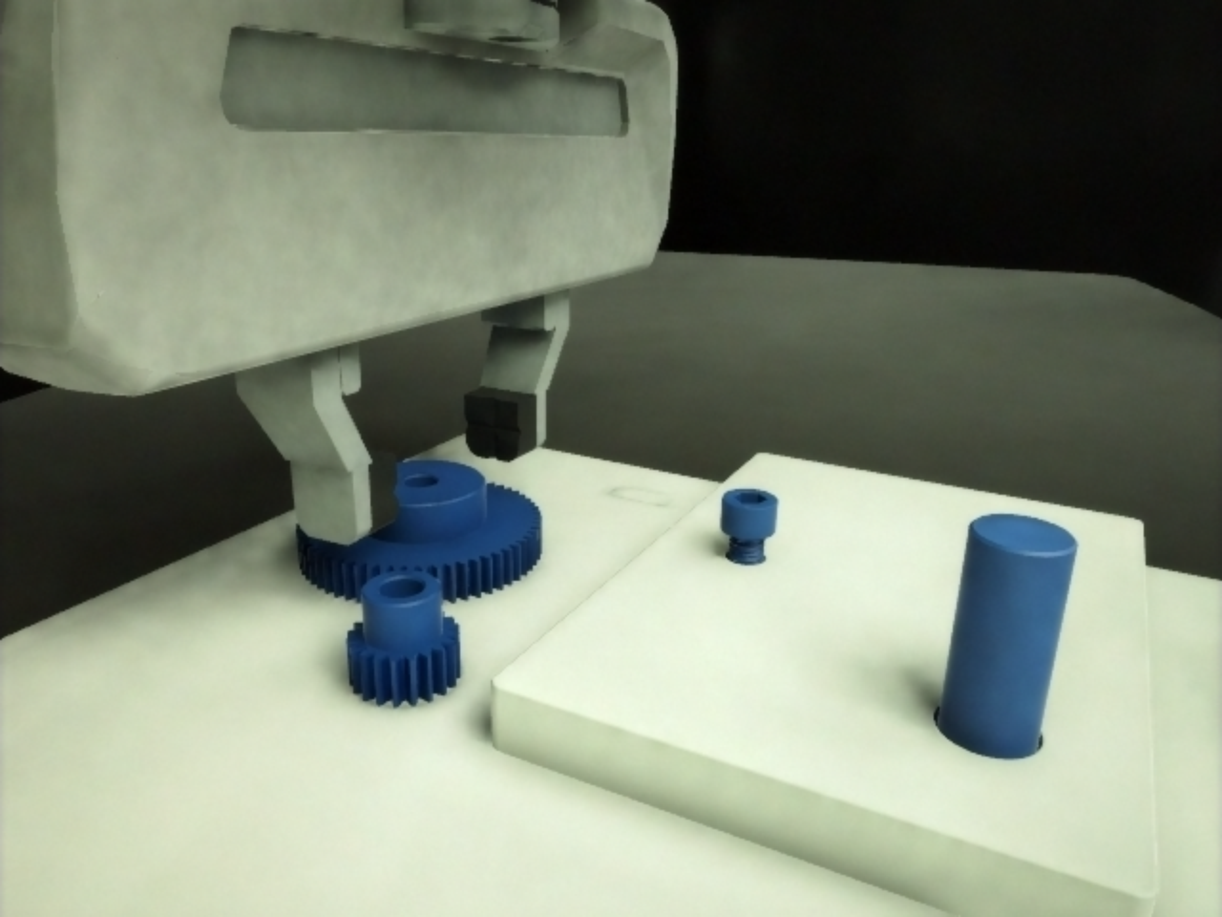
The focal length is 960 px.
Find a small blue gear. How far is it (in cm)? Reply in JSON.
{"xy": [409, 658], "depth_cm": 18.4}
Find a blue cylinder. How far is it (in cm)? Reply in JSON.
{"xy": [1018, 570], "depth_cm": 14.5}
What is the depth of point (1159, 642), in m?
0.218
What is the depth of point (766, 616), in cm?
19.7
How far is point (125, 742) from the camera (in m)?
0.174
